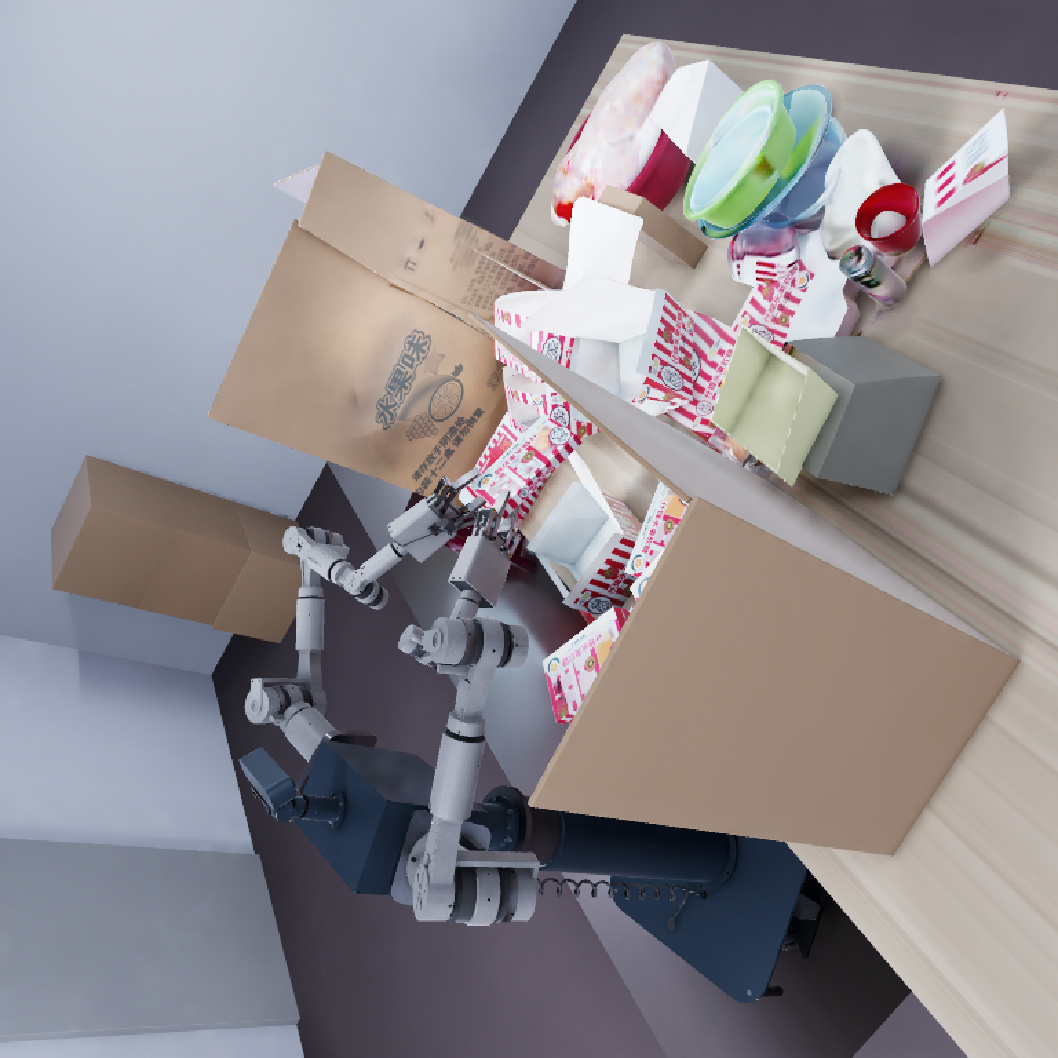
Q1. Give an estimate of the distance between the pale yellow crate seen at (x=770, y=408) and the green basin seen at (x=743, y=192). A rough figure will do.
A1. 0.4m

Q2. What's the straight distance from the snack box seen at (x=548, y=434) over to the grey box seen at (x=861, y=453)? A rough figure will do.
A2. 0.6m

Q3. Can you estimate how wide the pale yellow crate seen at (x=770, y=408) actually is? A rough figure will do.
A3. 0.2m

